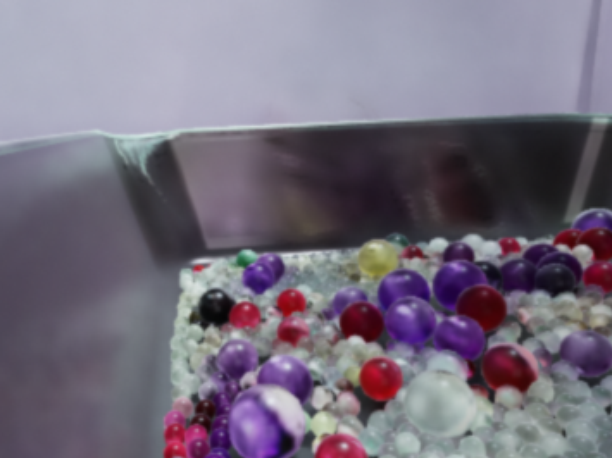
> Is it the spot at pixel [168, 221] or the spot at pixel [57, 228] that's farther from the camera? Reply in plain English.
Of the spot at pixel [168, 221] and the spot at pixel [57, 228], the more remote from the camera is the spot at pixel [168, 221].
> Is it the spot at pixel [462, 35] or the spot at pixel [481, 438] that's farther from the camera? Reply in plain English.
Of the spot at pixel [462, 35] and the spot at pixel [481, 438], the more remote from the camera is the spot at pixel [462, 35].
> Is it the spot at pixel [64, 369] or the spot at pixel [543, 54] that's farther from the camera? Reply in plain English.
Of the spot at pixel [64, 369] and the spot at pixel [543, 54], the more remote from the camera is the spot at pixel [543, 54].
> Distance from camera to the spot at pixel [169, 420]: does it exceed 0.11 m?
No
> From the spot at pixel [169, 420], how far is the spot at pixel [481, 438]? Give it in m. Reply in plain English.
The direct distance between the spot at pixel [169, 420] and the spot at pixel [481, 438] works out to 0.049 m.
